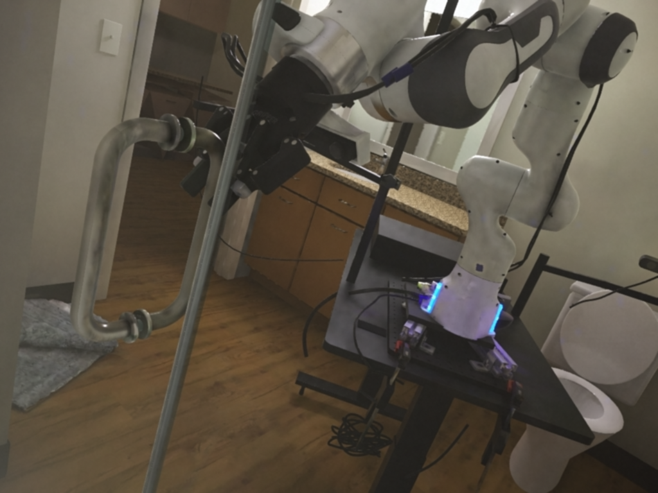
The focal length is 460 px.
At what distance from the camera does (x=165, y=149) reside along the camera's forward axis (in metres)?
0.410

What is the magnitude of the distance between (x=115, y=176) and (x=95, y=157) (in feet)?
0.068

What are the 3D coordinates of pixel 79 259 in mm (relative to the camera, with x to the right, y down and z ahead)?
(-215, 11, 399)

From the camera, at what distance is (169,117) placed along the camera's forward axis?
0.404m

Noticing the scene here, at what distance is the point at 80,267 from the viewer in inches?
15.73

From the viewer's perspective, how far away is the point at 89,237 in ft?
1.280

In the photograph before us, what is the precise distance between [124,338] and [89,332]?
49 millimetres

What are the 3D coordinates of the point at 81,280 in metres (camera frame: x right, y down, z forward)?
(-0.214, 0.029, 0.402)

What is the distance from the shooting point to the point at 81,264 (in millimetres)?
398

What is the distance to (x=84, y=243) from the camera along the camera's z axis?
39.2cm

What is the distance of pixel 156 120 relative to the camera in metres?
0.395

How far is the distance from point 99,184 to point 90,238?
0.048 metres

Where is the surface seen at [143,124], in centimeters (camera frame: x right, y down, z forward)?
(-15.3, -10.1, 38.3)

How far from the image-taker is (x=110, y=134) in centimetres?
37.0

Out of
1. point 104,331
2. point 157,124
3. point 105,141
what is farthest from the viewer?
point 104,331

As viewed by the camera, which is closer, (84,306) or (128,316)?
(84,306)

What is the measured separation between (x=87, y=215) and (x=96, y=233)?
0.056 ft

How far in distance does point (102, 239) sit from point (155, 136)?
0.099 meters

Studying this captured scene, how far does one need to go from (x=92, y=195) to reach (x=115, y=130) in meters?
0.056

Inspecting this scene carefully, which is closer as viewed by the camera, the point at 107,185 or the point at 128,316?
the point at 107,185

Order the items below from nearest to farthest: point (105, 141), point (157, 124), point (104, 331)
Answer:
1. point (105, 141)
2. point (157, 124)
3. point (104, 331)

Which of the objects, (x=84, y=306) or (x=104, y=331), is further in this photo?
(x=104, y=331)

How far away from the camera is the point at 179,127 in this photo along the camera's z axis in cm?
40.2
